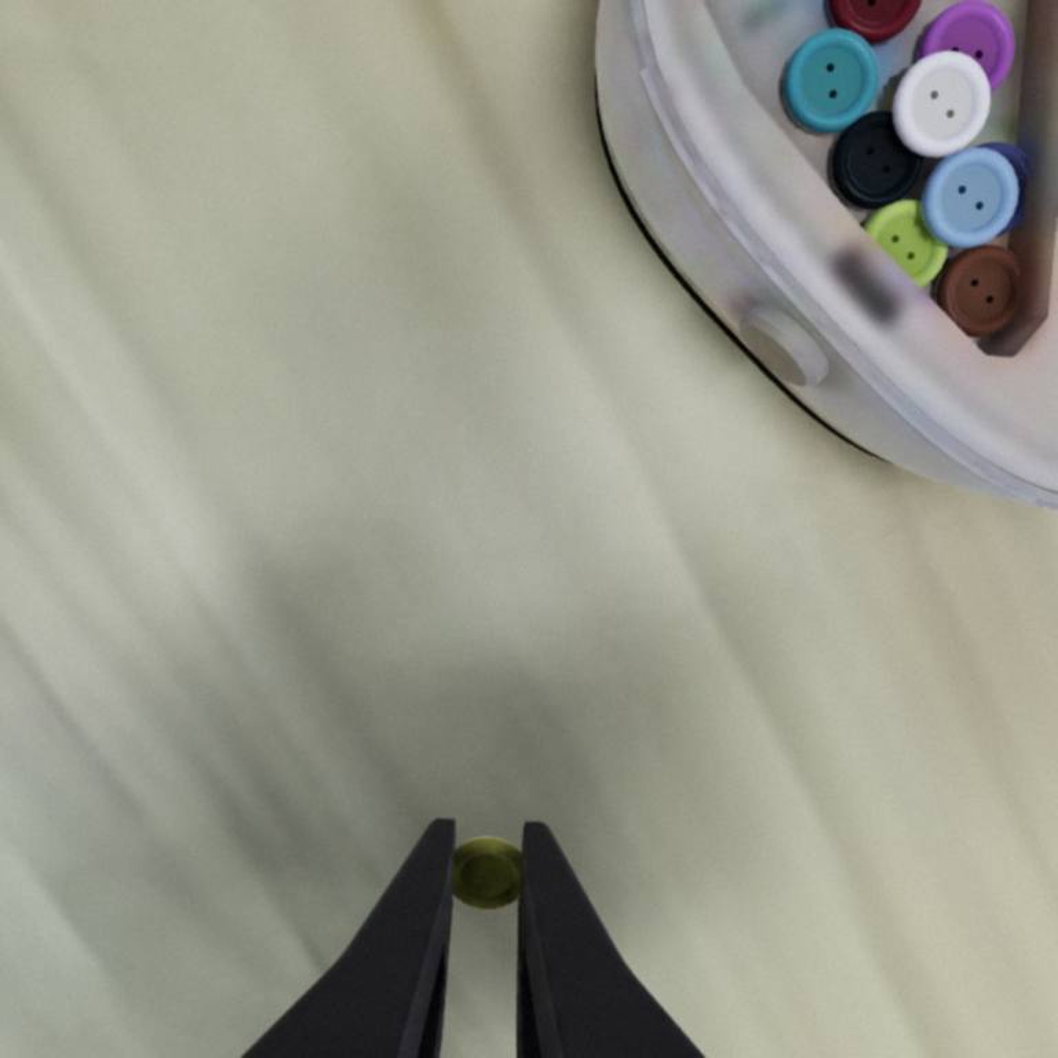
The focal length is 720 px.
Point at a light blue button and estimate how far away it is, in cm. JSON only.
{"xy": [980, 207], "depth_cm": 8.9}
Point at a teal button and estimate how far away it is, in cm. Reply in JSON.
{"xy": [849, 70], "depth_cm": 8.8}
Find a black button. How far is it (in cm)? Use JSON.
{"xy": [871, 139], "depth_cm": 9.0}
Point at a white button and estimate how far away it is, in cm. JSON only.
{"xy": [930, 101], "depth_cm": 8.6}
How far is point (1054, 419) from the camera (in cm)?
9.0
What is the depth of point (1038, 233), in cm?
8.9
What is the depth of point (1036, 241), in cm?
8.9
